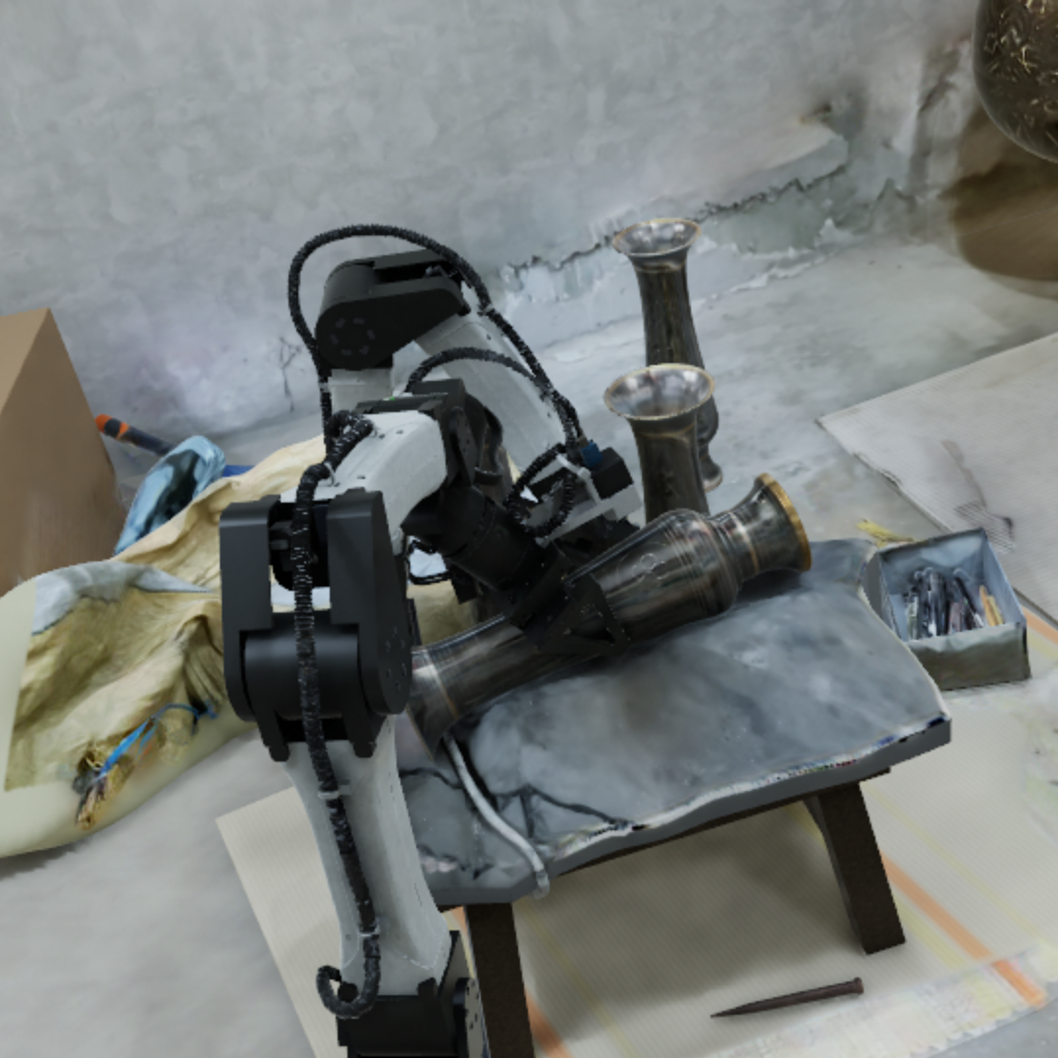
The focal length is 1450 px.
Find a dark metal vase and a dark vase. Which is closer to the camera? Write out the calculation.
Dark metal vase: at (689, 587), depth ≈ 112.9 cm
Dark vase: at (662, 277), depth ≈ 171.6 cm
Comparison: 112.9 < 171.6
Closer to the camera: dark metal vase
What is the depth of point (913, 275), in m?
2.299
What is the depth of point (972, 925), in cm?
123.8
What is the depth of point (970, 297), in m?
2.206
